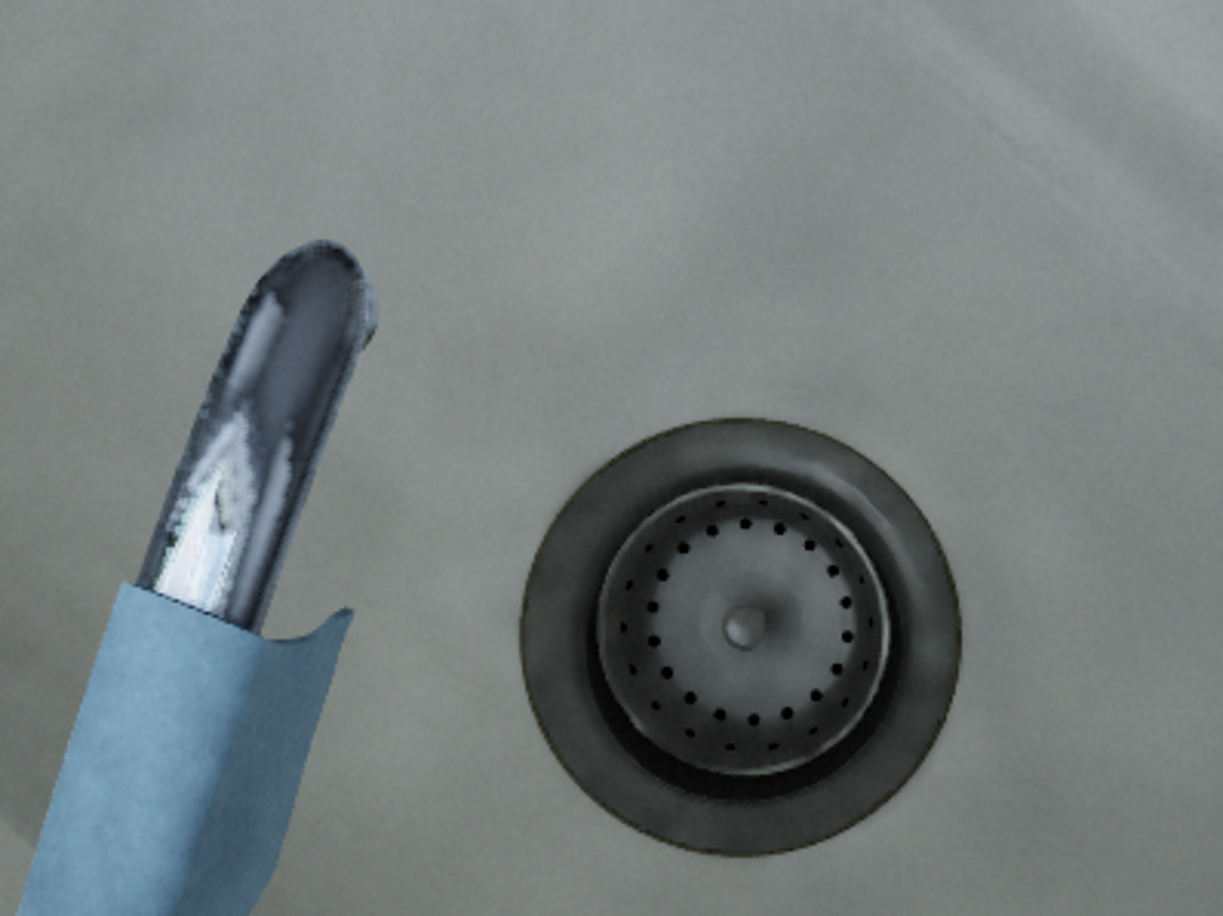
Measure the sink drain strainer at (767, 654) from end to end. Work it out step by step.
Real span ≈ 7.9 cm
Opposite edges: (639, 525), (847, 734)
Apparent span = √((847 − 639)² + (734 − 525)²) = 295 px
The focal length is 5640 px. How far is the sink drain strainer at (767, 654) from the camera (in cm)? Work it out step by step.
Distance from the camera = focal length × real span / apparent span = 5640 × 7.9 / 295 = 151.0 cm
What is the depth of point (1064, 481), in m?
1.495
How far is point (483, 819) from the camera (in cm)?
150.0
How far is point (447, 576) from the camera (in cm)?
151.3
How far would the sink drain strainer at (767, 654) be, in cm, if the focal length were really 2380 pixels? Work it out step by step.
Distance from the camera = focal length × real span / apparent span = 2380 × 7.9 / 295 = 63.7 cm
